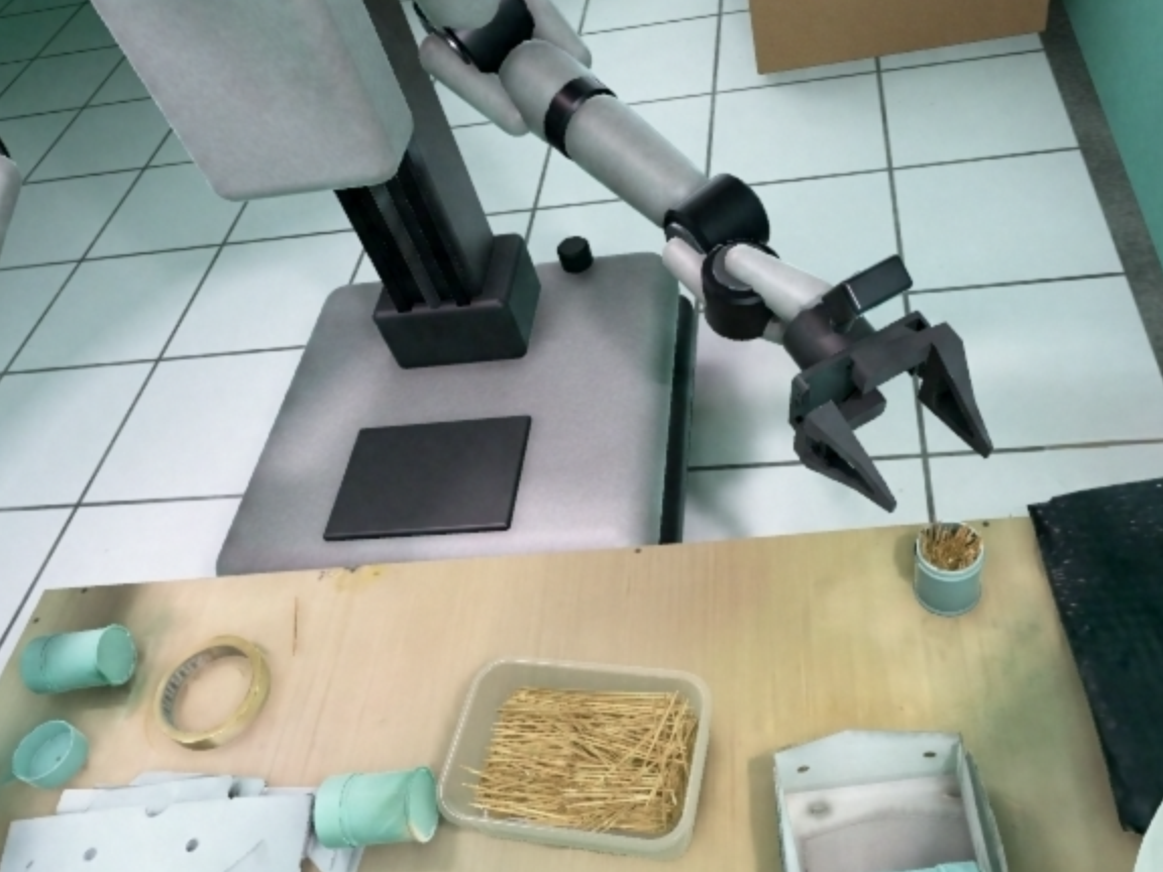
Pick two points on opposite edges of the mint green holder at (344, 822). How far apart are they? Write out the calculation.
True size ≈ 4.5 cm
Edge pixels: (372, 773), (378, 843)
Size in the image = sqrt((378 - 372)^2 + (843 - 773)^2) = 70 px
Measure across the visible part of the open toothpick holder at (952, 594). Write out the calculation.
True size ≈ 4.5 cm
Edge pixels: (915, 572), (980, 579)
Size in the image = sqrt((980 - 915)^2 + (579 - 572)^2) = 65 px
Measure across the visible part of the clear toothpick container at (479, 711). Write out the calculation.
True size ≈ 17.2 cm
Edge pixels: (454, 734), (702, 769)
Size in the image = sqrt((702 - 454)^2 + (769 - 734)^2) = 250 px
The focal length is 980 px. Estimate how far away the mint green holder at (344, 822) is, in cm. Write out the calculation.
Distance = focal length * true size / size in the image = 980 * 4.5 / 70 = 63.0 cm
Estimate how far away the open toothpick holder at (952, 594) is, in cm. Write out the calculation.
Distance = focal length * true size / size in the image = 980 * 4.5 / 65 = 67.8 cm
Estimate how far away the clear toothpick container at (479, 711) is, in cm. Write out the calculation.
Distance = focal length * true size / size in the image = 980 * 17.2 / 250 = 67.4 cm
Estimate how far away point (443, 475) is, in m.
1.010
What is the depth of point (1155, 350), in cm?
119.8
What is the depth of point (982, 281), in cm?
132.9
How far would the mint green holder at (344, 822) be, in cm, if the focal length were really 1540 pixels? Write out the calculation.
Distance = focal length * true size / size in the image = 1540 * 4.5 / 70 = 99.0 cm
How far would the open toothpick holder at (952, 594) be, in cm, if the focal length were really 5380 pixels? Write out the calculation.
Distance = focal length * true size / size in the image = 5380 * 4.5 / 65 = 372.5 cm
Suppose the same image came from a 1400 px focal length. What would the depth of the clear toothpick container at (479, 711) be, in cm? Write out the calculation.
Distance = focal length * true size / size in the image = 1400 * 17.2 / 250 = 96.3 cm
